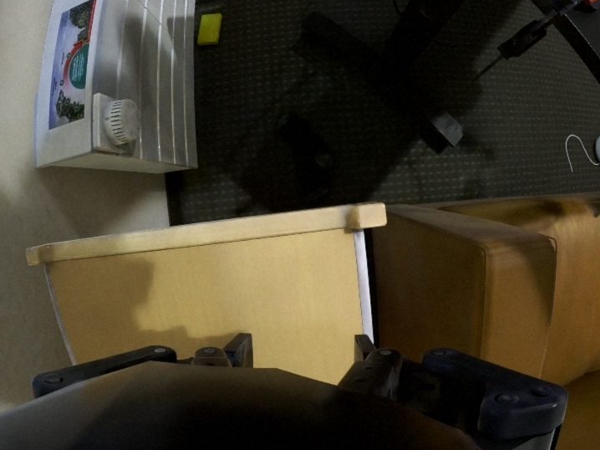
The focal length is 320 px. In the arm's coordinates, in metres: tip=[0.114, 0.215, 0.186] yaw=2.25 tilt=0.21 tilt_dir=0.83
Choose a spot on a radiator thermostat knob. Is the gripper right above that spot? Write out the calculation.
Radiator thermostat knob: at (114, 125)
Going straight down, the gripper lands at: (305, 283)
Gap right in the image ≈ -0.258 m
Gap up in the image ≈ 0.175 m
Image right, in the arm's axes = (cos(yaw), sin(yaw)) = (cos(2.25), sin(2.25)) = (-0.628, 0.778)
Image up, in the arm's axes = (-sin(yaw), cos(yaw)) = (-0.778, -0.628)
Move = gap right * image right + gap up * image up = -0.258 * (-0.628, 0.778) + 0.175 * (-0.778, -0.628) = (0.026, -0.311) m
Target = tip + move = (0.114, 0.215) + (0.026, -0.311) = (0.140, -0.096) m
Distance to move = sqrt(0.026^2 + (-0.311)^2) = 0.312 m
Lined up (within 0.02 m)? 0.312 >= 0.02, so no
